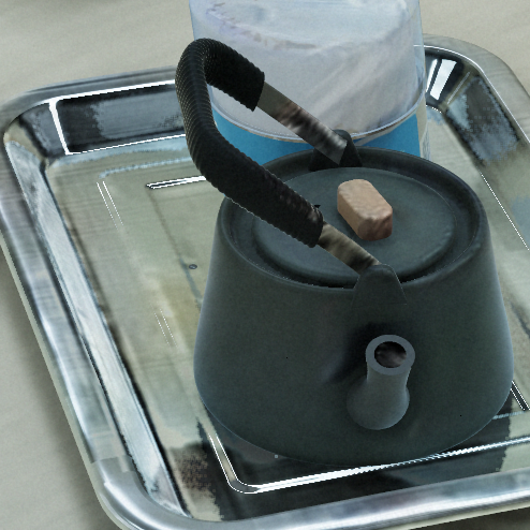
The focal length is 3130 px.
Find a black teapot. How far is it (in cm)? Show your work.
Location: (433, 335)
Endpoints: (210, 257), (491, 239)
Size in pixels = √((491 − 210)² + (257 − 239)²) = 282 px
Actual size ≈ 8.3 cm
Distance = focal length × actual size ÷ size in pixels = 3130 × 8.3 ÷ 282 = 92.1 cm
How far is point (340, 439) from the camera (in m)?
0.915
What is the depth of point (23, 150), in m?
1.056
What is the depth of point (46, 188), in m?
1.048
